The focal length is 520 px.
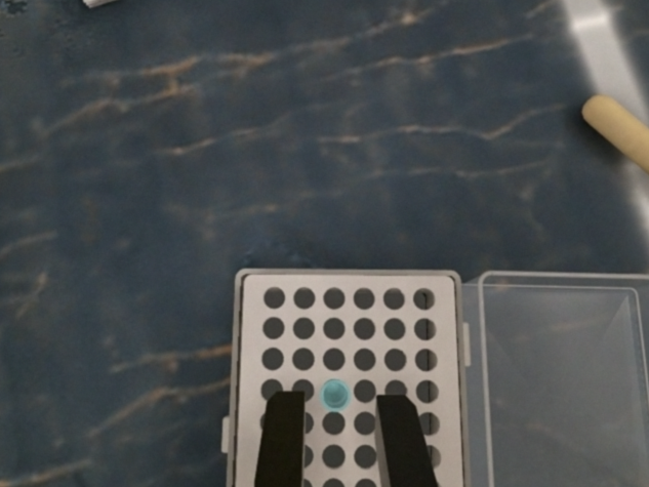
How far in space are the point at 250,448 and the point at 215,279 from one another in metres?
0.091

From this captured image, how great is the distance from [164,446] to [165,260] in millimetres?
83

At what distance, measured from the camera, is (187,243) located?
245 mm

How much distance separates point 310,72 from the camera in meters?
0.264

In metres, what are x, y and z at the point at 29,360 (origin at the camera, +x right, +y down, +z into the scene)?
(-0.134, 0.053, 0.233)

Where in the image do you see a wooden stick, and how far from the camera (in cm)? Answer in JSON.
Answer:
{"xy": [617, 126], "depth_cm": 24.4}

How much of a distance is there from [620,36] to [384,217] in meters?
0.159

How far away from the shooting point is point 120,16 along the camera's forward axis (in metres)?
0.270

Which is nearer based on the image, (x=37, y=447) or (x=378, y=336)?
(x=378, y=336)

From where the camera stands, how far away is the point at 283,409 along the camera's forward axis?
0.141 metres

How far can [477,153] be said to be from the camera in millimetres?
255

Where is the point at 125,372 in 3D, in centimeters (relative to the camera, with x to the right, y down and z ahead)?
(-9.0, 5.8, 23.2)

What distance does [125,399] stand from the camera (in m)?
0.230

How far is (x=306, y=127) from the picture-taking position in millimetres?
257

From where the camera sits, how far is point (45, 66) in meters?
0.263

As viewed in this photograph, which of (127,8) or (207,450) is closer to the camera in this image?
(207,450)

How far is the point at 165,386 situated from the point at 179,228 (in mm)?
73

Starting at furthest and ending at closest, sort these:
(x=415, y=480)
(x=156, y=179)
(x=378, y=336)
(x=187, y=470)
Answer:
(x=156, y=179) → (x=187, y=470) → (x=378, y=336) → (x=415, y=480)
